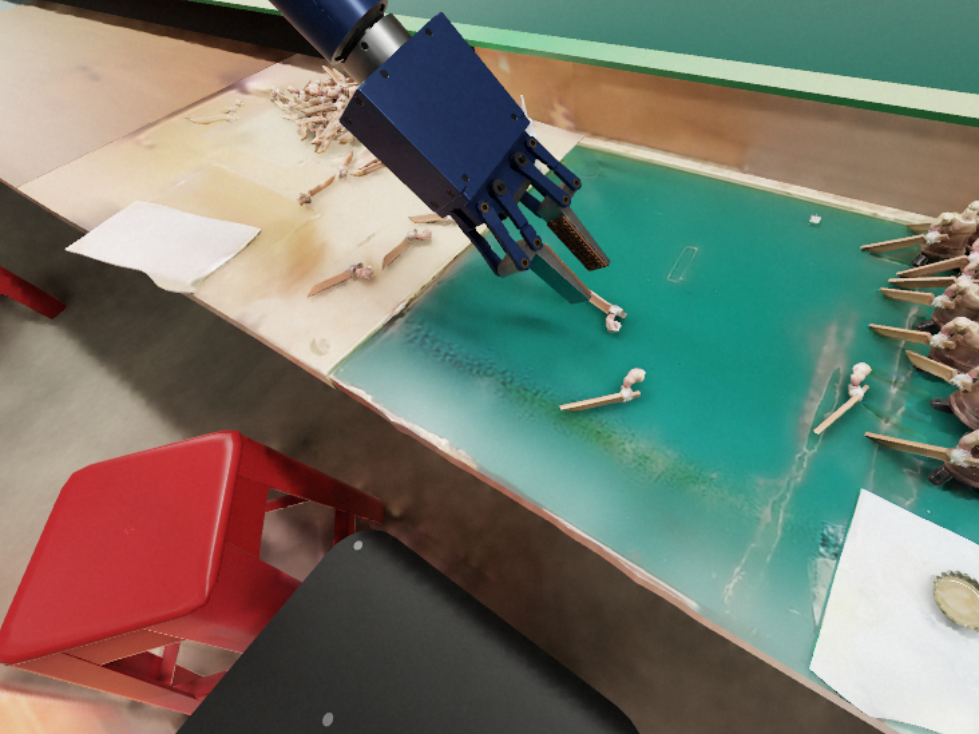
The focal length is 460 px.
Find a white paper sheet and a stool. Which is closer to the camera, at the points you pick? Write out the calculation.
White paper sheet: at (930, 675), depth ≈ 23.0 cm
Stool: at (155, 544), depth ≈ 60.0 cm
Depths: 23.0 < 60.0
Closer to the camera: white paper sheet
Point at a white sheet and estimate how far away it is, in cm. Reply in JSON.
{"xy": [165, 254], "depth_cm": 50.4}
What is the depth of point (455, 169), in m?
0.275
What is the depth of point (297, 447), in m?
1.190
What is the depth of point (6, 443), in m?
1.283
